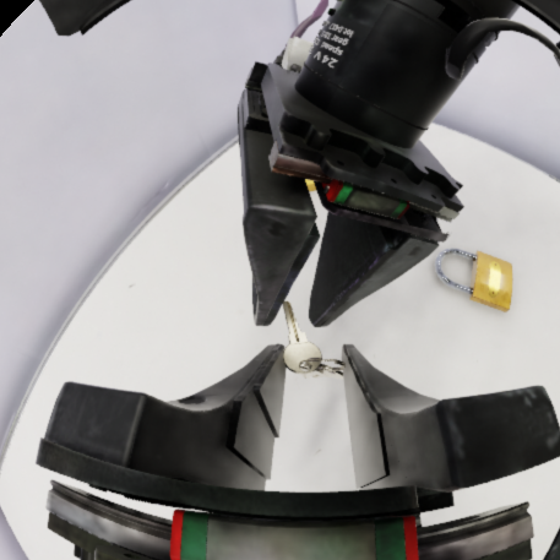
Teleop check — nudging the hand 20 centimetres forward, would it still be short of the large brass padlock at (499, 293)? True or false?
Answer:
false
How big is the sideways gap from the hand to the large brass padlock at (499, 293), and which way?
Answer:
21.0 centimetres to the right
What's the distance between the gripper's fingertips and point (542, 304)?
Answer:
approximately 32.2 centimetres
